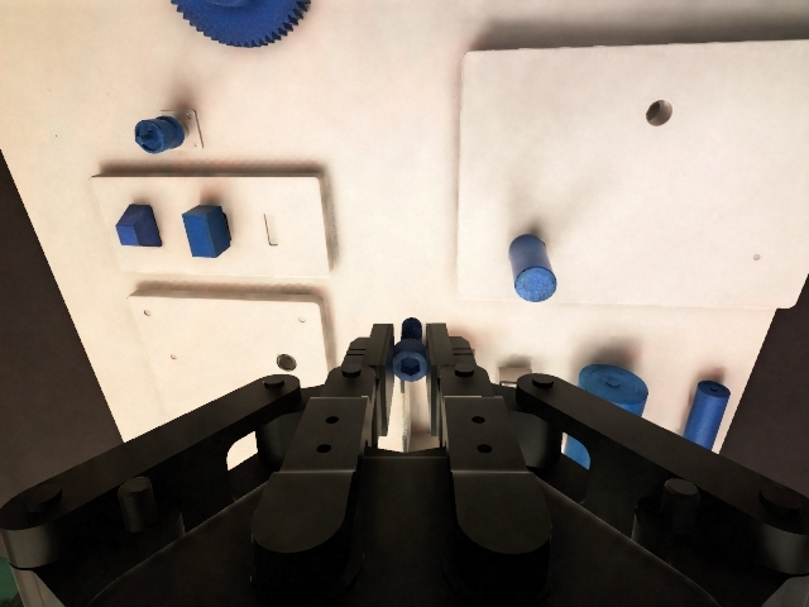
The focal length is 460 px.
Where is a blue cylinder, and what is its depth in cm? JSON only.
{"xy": [536, 267], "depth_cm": 17.5}
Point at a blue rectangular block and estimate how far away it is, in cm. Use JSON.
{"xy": [201, 224], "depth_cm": 21.2}
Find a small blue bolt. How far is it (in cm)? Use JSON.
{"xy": [410, 364], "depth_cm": 15.9}
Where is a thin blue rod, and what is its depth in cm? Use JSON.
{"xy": [699, 420], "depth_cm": 24.2}
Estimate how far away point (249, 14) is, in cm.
18.2
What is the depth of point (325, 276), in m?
0.234
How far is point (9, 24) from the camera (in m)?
0.204
